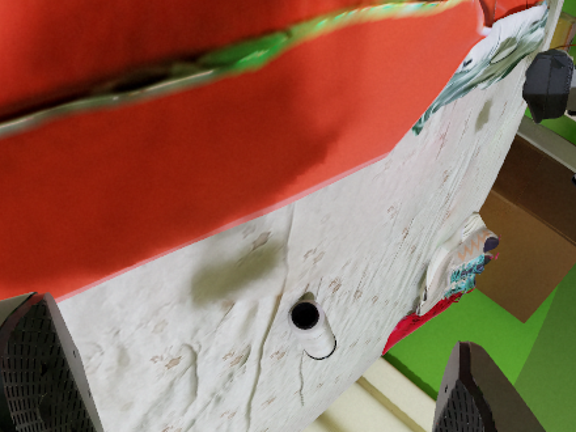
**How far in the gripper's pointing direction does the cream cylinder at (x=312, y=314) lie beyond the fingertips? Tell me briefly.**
Around 10.8 inches to go.

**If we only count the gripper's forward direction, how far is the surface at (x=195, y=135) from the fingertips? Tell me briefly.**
1.7 inches from the fingertips.

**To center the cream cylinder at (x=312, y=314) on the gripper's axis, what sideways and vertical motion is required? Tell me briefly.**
Move 2.0 inches to the right and 7.8 inches down.

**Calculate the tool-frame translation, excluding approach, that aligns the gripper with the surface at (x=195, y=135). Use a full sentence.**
Move the gripper 0.8 inches to the left and 1.7 inches up.

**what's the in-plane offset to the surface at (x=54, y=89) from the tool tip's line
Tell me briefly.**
Correction is 2.0 inches to the left and 2.4 inches up.

